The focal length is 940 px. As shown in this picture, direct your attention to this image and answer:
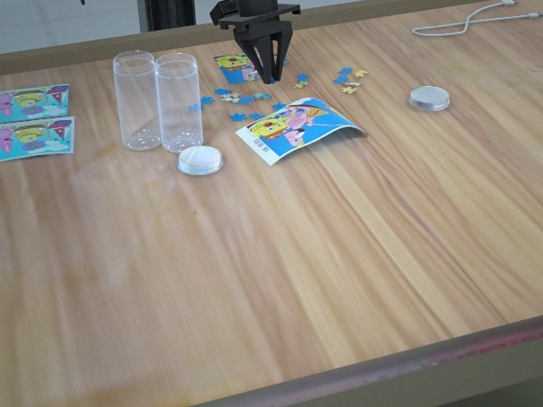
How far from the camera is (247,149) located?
4.050 ft

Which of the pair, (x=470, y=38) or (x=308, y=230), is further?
(x=470, y=38)

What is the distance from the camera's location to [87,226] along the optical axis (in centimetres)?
109.2

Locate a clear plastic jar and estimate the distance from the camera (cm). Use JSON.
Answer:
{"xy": [179, 131], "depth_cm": 120.5}

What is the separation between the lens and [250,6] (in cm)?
129.2

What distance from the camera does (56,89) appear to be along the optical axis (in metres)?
1.39

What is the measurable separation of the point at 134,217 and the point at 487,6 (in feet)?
2.72

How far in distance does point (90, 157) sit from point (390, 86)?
454 mm

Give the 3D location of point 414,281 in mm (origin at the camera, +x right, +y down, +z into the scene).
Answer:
(151, 83, 989)

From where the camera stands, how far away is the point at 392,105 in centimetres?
133.0

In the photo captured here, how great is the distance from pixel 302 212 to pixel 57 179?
1.039 ft

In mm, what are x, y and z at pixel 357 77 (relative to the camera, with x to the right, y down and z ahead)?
(128, -189, 1404)

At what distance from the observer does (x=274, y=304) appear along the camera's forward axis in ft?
3.16

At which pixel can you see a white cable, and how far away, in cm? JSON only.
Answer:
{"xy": [535, 15], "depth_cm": 158.2}

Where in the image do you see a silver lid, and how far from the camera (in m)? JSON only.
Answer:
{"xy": [211, 163], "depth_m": 1.182}

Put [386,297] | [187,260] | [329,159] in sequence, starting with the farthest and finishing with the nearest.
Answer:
[329,159] → [187,260] → [386,297]

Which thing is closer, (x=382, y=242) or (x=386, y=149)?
(x=382, y=242)

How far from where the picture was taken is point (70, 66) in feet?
4.80

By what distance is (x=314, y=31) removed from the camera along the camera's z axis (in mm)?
1558

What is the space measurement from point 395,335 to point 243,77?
0.61 metres
